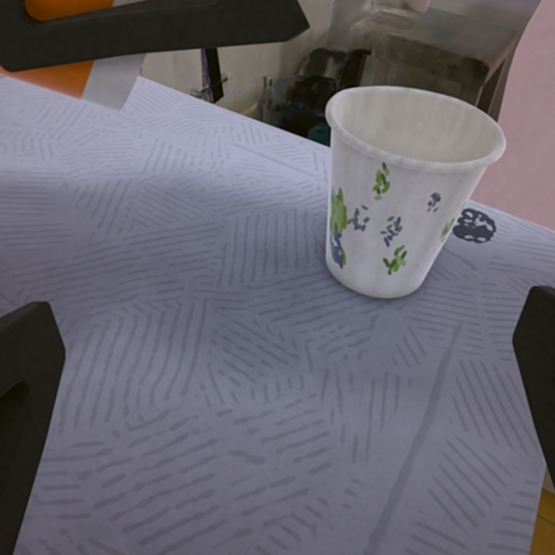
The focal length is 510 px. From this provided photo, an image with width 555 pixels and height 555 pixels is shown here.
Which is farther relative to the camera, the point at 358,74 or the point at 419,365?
the point at 358,74

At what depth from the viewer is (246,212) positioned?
0.287 meters

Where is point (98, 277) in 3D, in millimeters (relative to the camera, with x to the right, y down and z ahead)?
(-83, 0, 237)

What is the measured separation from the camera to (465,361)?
22.3 cm

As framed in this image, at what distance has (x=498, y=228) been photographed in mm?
303

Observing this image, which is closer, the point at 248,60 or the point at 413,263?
the point at 413,263

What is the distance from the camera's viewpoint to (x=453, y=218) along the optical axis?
0.218 m

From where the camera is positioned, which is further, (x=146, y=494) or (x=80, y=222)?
(x=80, y=222)

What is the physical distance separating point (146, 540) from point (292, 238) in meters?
0.163

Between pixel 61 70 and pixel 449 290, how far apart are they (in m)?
0.198

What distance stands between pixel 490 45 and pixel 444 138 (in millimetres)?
731

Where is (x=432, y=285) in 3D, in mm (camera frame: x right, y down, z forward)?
(79, 4, 258)

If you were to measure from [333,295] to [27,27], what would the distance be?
0.542ft

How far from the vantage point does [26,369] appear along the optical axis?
0.085 m

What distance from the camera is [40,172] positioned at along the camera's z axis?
0.294 meters

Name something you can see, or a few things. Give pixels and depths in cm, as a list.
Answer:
- white paper cup [423, 172]: 19.2 cm

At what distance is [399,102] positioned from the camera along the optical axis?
0.786 feet

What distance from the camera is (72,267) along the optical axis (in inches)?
9.43
